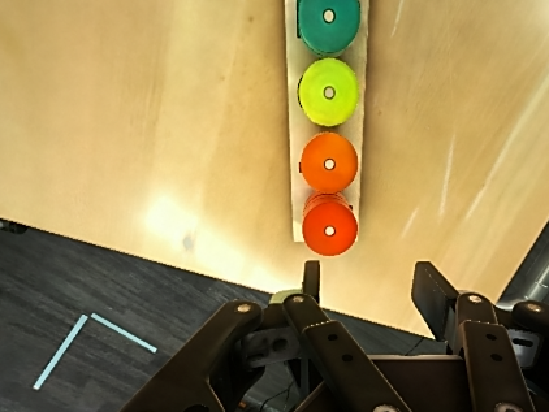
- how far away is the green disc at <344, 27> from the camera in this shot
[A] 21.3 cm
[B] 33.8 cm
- A
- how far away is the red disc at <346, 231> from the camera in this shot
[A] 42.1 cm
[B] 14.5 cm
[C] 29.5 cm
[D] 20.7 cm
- D
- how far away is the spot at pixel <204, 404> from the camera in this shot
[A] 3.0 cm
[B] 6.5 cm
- B
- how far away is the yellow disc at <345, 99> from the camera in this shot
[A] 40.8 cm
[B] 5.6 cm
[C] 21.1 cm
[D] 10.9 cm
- C
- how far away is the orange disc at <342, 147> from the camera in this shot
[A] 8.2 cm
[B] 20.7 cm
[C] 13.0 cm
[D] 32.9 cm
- B
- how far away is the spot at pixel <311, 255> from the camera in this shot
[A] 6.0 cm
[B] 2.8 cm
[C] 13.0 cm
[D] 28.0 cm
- D
